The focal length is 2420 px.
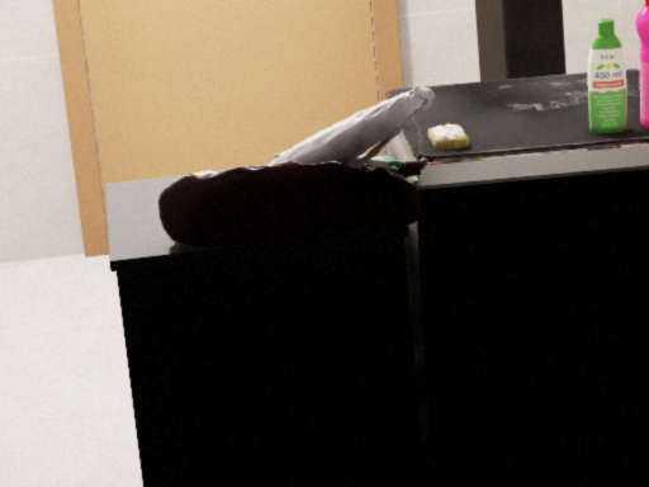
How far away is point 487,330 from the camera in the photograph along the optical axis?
464.7 centimetres

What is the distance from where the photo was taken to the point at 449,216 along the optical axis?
456.5cm

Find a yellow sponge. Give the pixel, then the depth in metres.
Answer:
[455,138], 4.519 metres

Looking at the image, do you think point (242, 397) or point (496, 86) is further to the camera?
point (496, 86)

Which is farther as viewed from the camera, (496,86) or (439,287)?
(496,86)

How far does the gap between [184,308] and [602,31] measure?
3.064ft

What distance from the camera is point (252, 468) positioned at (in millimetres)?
4578

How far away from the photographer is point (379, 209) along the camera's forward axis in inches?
174.47

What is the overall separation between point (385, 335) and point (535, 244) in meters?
0.34

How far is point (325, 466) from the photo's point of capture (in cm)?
459.2

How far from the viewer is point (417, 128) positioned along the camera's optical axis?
466.6 centimetres

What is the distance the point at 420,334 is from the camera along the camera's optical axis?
15.369 ft

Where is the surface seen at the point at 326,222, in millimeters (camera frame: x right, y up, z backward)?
(3, 38, -4431)

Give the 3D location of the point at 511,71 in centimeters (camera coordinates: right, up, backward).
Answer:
(41.9, 38.5, -541.2)

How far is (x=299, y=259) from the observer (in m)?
4.46

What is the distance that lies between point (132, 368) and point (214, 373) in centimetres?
15.4

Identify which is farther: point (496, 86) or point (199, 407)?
point (496, 86)

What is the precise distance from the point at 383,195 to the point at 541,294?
1.373ft
